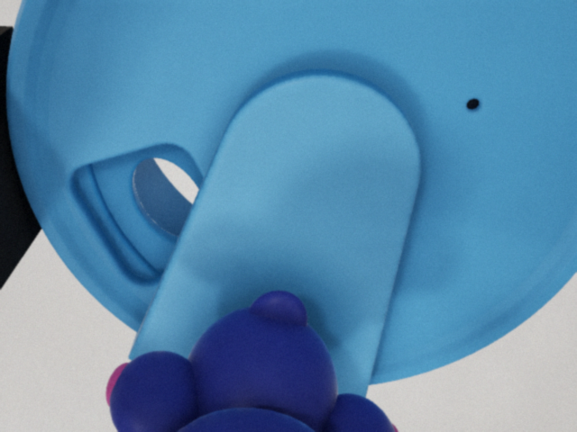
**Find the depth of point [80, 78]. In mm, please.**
81 mm

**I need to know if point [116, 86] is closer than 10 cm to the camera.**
Yes

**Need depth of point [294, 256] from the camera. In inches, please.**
3.5 in

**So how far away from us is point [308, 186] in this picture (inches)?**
3.3 in

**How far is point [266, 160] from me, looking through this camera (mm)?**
81 mm

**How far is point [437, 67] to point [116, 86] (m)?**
0.038 m

